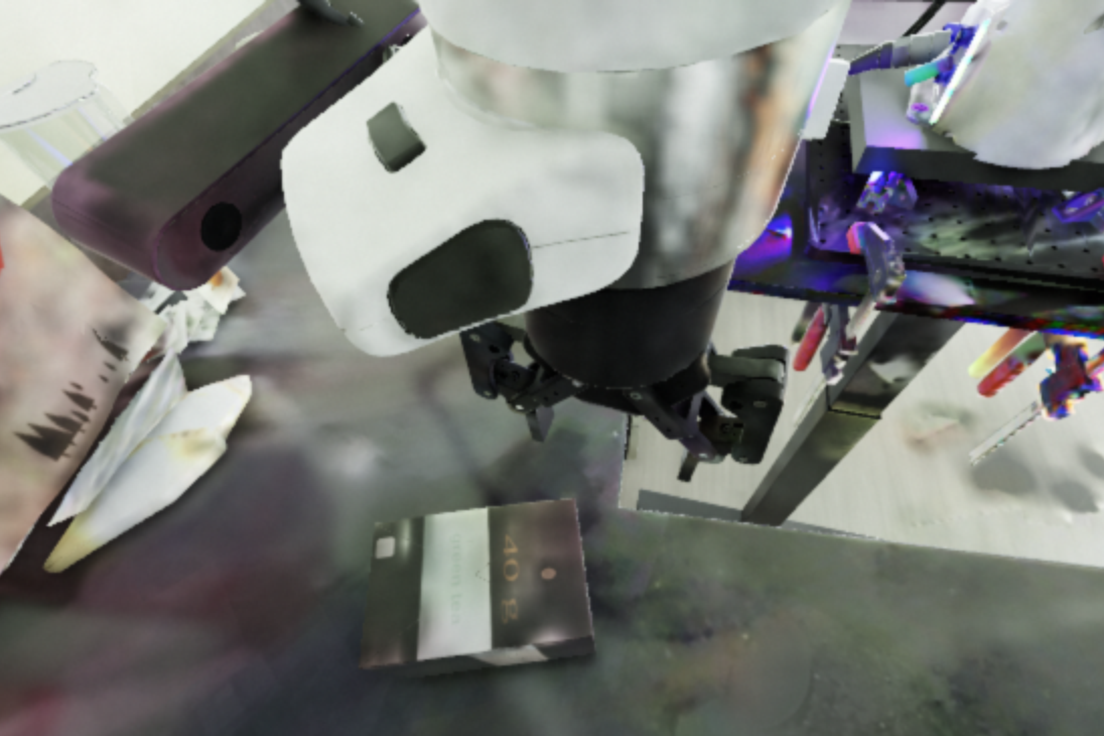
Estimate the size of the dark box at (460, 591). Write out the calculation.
Actual span ≈ 12.8 cm
Endpoints: (367, 604), (586, 574)
Span in pixels = sqrt((586 - 367)^2 + (604 - 574)^2) = 221 px
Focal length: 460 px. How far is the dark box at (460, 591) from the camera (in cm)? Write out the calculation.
Depth = focal length * actual span / span in pixels = 460 * 12.8 / 221 = 26.6 cm
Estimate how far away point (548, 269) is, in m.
0.101
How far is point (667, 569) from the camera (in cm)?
35.0
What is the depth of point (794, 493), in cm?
92.1
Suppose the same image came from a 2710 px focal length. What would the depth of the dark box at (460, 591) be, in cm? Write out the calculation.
Depth = focal length * actual span / span in pixels = 2710 * 12.8 / 221 = 157.0 cm
